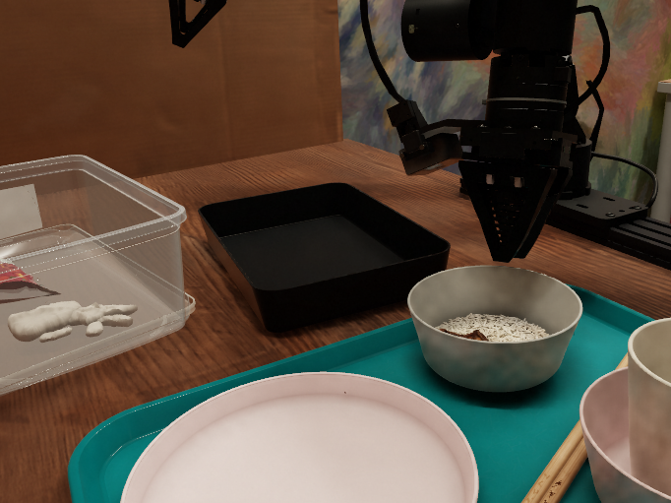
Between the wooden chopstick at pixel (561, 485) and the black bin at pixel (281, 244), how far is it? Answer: approx. 0.444 m
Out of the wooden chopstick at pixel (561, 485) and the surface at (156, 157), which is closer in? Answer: the wooden chopstick at pixel (561, 485)
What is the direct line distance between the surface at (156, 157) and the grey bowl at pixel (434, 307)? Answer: approx. 0.713 m
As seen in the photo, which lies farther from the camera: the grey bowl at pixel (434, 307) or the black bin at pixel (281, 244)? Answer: the black bin
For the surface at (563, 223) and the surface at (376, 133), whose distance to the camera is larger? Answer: the surface at (376, 133)
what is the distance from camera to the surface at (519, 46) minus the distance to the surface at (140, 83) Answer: approx. -0.565 m
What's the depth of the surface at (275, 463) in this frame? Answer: approx. 0.369 m
